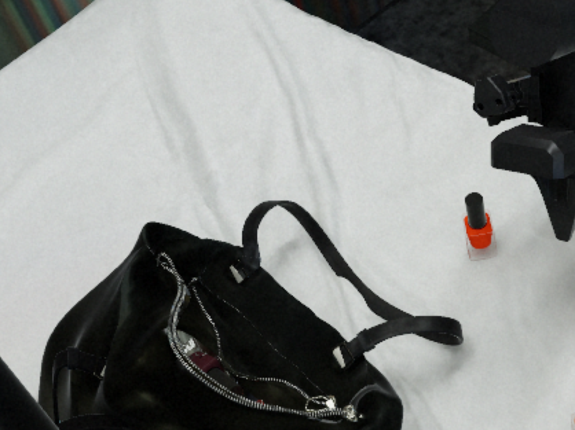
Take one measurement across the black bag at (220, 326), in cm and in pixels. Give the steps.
Actual size ~ 35.3 cm
Edges: (55, 326), (462, 326)
Apparent size = 462 - 55 = 407 px
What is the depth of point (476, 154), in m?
1.10
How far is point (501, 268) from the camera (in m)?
1.00
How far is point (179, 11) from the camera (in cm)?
135.4
